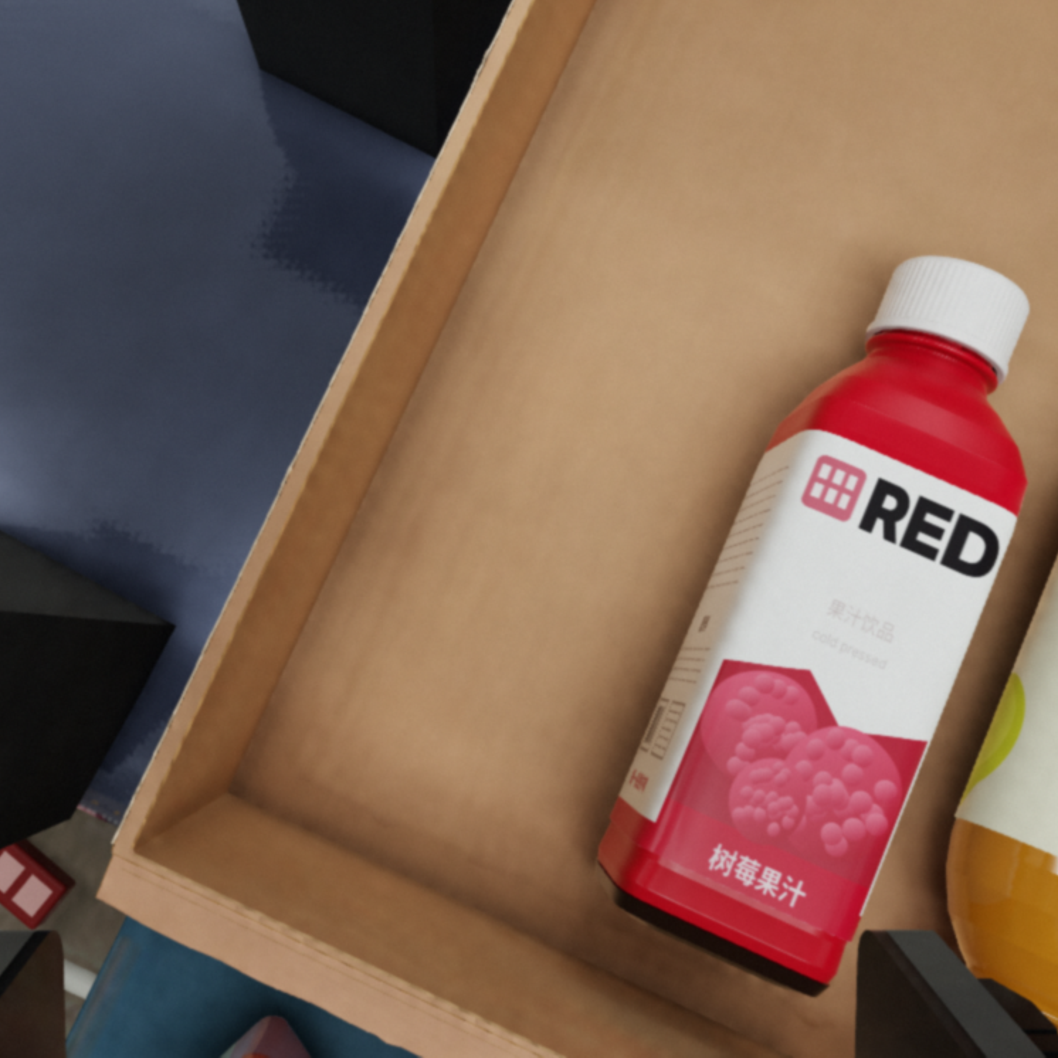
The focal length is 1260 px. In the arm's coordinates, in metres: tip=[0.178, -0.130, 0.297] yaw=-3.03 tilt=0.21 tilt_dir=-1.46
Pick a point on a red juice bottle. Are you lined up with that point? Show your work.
Red juice bottle: pixel (797, 665)
Spot straight below the gripper: (457, 781)
Offset right in the picture ≈ 0.083 m
Offset up in the picture ≈ 0.034 m
Picture right, in the arm's axes = (cos(yaw), sin(yaw)) = (cos(-3.03), sin(-3.03)) = (-0.994, -0.111)
Picture up, in the arm's axes = (-sin(yaw), cos(yaw)) = (0.111, -0.994)
Move = offset right × picture right + offset up × picture up = 0.083 × (-0.994, -0.111) + 0.034 × (0.111, -0.994) = (-0.079, -0.043) m
Goal = tip + move = (0.178, -0.130) + (-0.079, -0.043) = (0.099, -0.173) m
Length of the move = √((-0.079)² + (-0.043)²) = 0.090 m
Lined up (within 0.02 m)? 0.090 ≥ 0.02, so no
